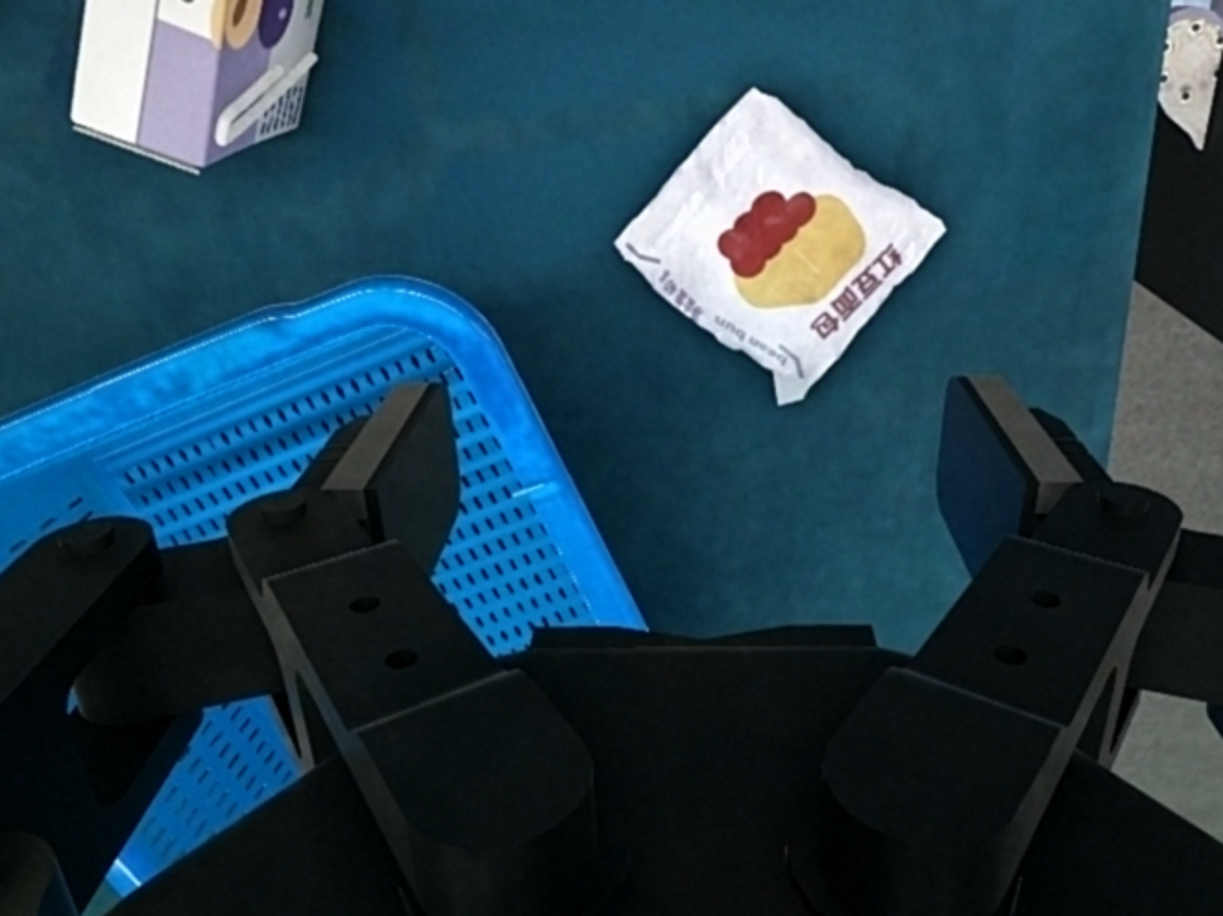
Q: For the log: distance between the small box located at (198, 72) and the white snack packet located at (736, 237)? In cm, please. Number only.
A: 19.0
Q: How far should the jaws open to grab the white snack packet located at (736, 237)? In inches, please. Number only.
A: 3.8
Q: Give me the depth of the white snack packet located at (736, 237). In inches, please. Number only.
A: 15.4
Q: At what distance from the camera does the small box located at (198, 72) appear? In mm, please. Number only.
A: 311
